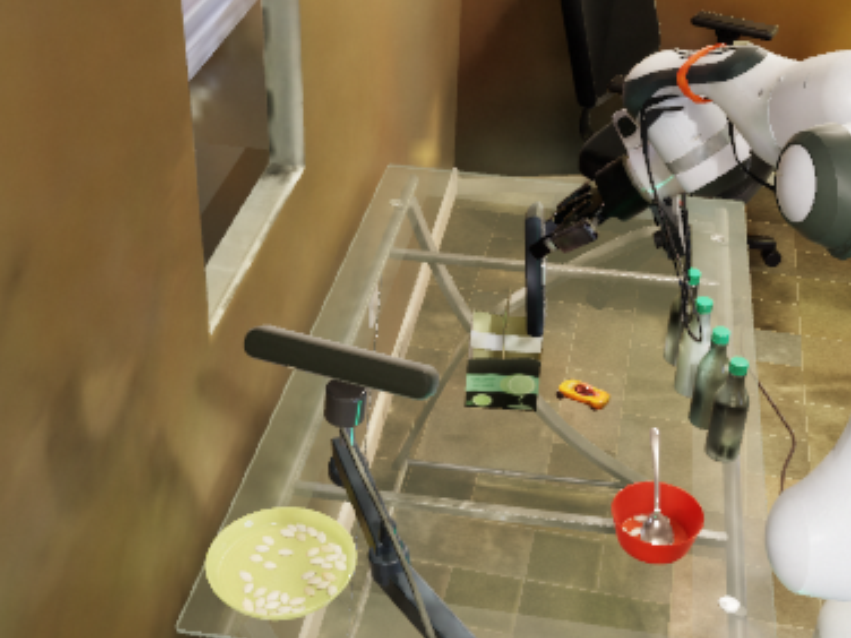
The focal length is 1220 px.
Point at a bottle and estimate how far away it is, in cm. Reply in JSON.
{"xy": [736, 406], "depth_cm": 168.2}
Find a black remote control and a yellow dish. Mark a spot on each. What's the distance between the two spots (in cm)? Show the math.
Black remote control: at (533, 270), depth ~ 165.9 cm
Yellow dish: at (243, 532), depth ~ 157.8 cm
Offset in the image plane ~ 51.0 cm
Depth offset = 165.9 - 157.8 = 8.1 cm
Total distance = sqrt(offset in the image plane**2 + depth offset**2) = sqrt(51.0**2 + 8.1**2) = 51.6 cm
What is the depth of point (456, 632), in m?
0.939
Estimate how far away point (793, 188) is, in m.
1.063
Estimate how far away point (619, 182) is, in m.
1.571
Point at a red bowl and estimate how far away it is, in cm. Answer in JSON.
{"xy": [693, 516], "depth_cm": 160.3}
